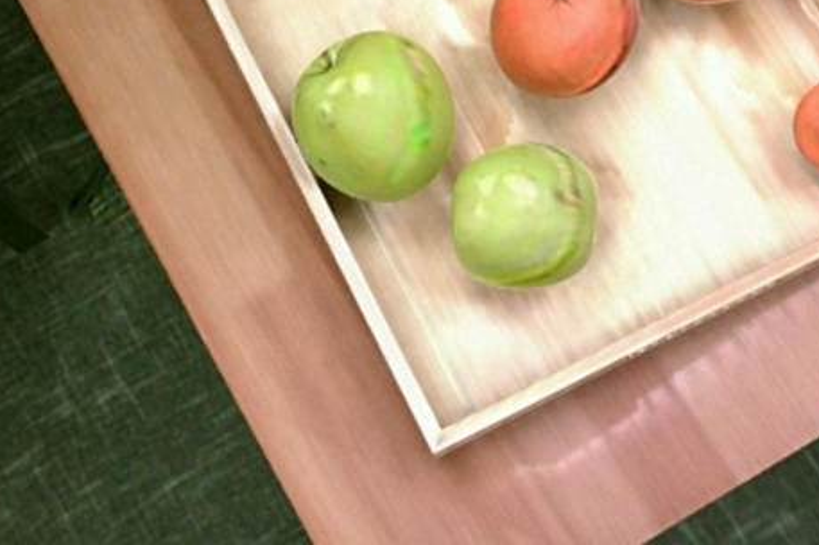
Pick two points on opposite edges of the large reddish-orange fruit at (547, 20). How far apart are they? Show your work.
Real span ≈ 7.2 cm
Edge pixels: (489, 20), (639, 20)
Span in pixels = 639 - 489 = 150 px
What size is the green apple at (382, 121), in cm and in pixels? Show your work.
Real span ≈ 8.3 cm
Edge pixels: (317, 56), (436, 175)
Span in pixels = √((436 - 317)² + (175 - 56)²) = 168 px
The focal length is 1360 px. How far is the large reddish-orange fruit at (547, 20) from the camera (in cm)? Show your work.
Distance from the camera = focal length · real span / span in pixels = 1360 · 7.2 / 150 = 65.3 cm
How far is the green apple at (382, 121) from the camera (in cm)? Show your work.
Distance from the camera = focal length · real span / span in pixels = 1360 · 8.3 / 168 = 67.2 cm
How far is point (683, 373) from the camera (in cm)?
66.3
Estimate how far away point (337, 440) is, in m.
0.671
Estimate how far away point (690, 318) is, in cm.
63.4
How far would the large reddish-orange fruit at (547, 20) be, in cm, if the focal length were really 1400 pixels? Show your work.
Distance from the camera = focal length · real span / span in pixels = 1400 · 7.2 / 150 = 67.2 cm
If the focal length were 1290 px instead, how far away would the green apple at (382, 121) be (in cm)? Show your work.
Distance from the camera = focal length · real span / span in pixels = 1290 · 8.3 / 168 = 63.7 cm
